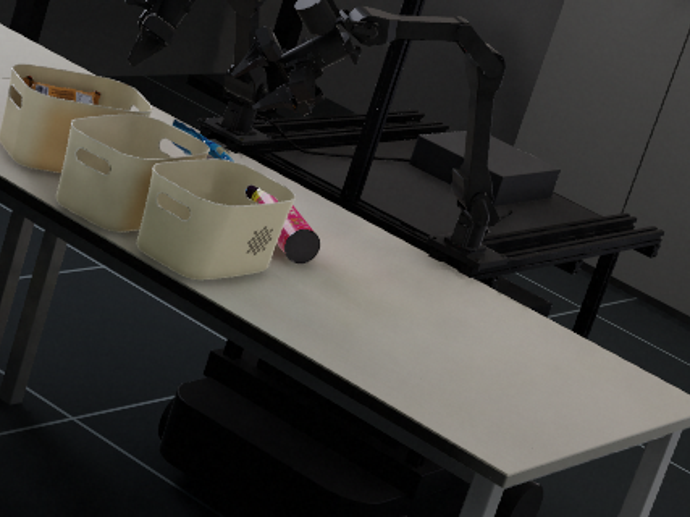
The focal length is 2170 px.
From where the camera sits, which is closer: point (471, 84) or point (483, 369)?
point (483, 369)

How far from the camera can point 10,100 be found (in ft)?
13.00

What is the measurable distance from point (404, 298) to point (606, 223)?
3.084ft

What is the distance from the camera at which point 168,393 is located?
5110mm

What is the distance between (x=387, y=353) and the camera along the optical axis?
361.2cm

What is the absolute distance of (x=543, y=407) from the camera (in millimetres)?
3599

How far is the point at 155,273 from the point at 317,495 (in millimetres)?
922

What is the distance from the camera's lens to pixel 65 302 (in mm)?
5438

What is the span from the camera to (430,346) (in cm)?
370.7

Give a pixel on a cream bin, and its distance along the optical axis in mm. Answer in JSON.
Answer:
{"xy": [122, 149], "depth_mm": 3933}

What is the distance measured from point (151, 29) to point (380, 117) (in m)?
0.61

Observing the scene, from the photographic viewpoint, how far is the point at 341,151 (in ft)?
15.38

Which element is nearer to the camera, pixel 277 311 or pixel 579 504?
pixel 277 311

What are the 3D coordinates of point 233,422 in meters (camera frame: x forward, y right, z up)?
(4.570, -0.234, -0.345)

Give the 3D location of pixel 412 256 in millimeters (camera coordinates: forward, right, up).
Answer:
(4145, 129, 5)

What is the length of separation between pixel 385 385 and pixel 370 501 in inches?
38.68

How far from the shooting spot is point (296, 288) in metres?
3.77

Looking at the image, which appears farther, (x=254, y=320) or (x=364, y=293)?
(x=364, y=293)
